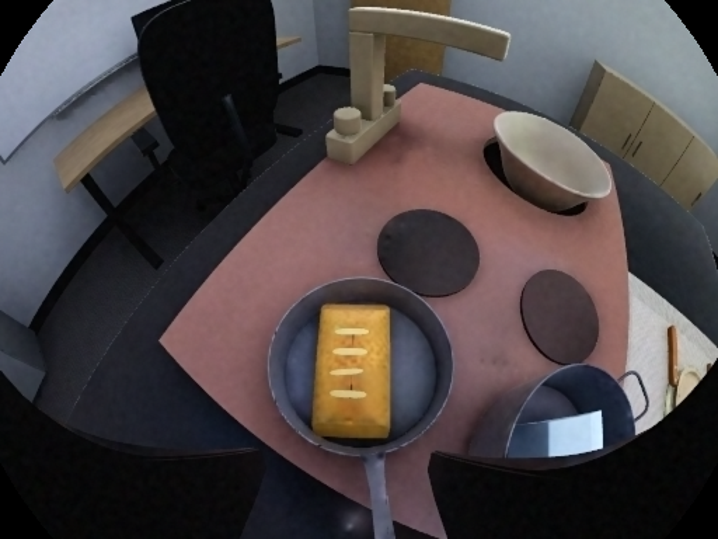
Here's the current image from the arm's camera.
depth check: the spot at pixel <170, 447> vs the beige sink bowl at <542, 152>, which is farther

beige sink bowl at <542, 152>

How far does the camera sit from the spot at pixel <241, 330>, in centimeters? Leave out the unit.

22

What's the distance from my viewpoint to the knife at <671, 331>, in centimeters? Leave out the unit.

22

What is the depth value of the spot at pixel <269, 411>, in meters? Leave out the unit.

0.18

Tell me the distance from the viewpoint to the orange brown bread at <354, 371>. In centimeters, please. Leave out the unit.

16

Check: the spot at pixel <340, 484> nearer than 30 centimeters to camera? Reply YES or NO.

YES.

